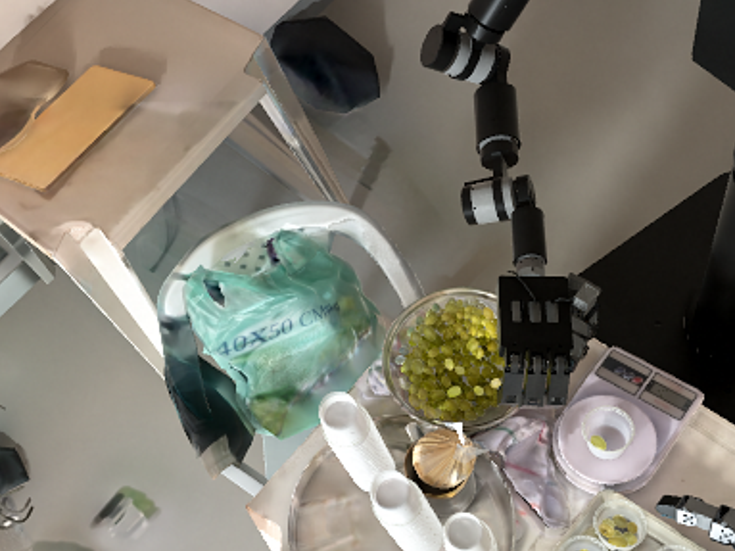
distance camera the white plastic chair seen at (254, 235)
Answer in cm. The range from the camera to the white plastic chair seen at (254, 235) is 191 cm.
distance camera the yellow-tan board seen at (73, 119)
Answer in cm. The range from the camera to the yellow-tan board seen at (73, 119) is 213 cm.
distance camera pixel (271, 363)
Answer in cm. The range from the camera to pixel (271, 363) is 185 cm.
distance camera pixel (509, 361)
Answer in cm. The range from the camera to pixel (509, 361) is 135 cm.
